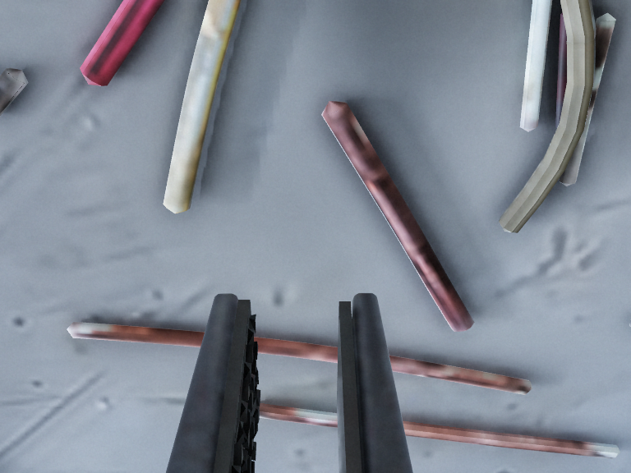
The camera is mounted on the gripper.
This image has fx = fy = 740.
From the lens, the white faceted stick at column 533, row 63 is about 142 mm away.
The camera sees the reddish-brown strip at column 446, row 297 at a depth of 172 mm.
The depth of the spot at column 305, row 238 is 168 mm.
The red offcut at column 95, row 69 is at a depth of 142 mm.
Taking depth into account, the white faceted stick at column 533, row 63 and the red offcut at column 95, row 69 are 85 mm apart.
